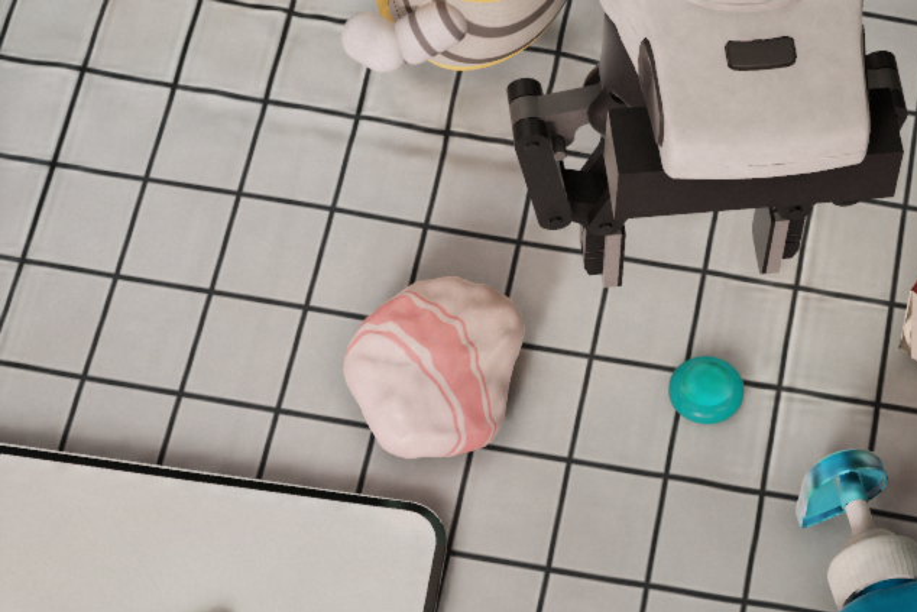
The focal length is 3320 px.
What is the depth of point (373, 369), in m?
1.266
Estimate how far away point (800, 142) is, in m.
1.011
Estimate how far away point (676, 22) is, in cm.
101.8
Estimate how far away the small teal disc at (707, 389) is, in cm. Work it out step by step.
Physical span ≈ 2.9 cm
Edge pixels: (668, 389), (743, 389)
Span in pixels = 743 - 668 = 75 px
Depth = focal length · physical span / span in pixels = 3320 · 2.9 / 75 = 128.4 cm
